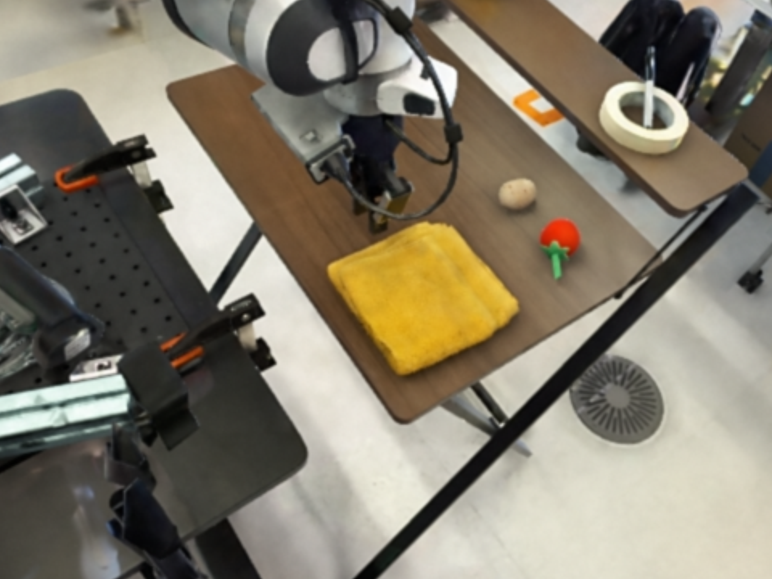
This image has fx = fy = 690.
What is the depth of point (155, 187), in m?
0.86
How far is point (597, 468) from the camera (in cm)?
152.3
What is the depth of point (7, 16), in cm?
206.6
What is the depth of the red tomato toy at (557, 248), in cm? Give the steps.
True size ~ 5.0 cm
Endpoints: (545, 254), (580, 238)
Size in the image = sqrt((580 - 545)**2 + (254 - 238)**2) = 38 px
Distance = focal length * true size / size in the image = 690 * 5.0 / 38 = 90.8 cm
